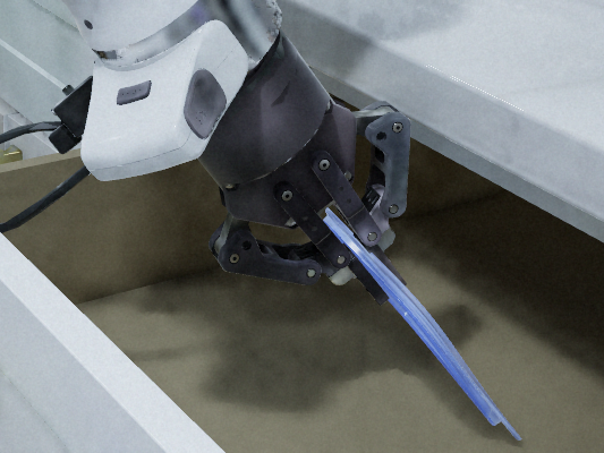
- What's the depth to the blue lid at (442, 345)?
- 29.4 in.
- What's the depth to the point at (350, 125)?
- 29.5 in.
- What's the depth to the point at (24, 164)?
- 34.6 in.
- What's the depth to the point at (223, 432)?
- 31.6 in.
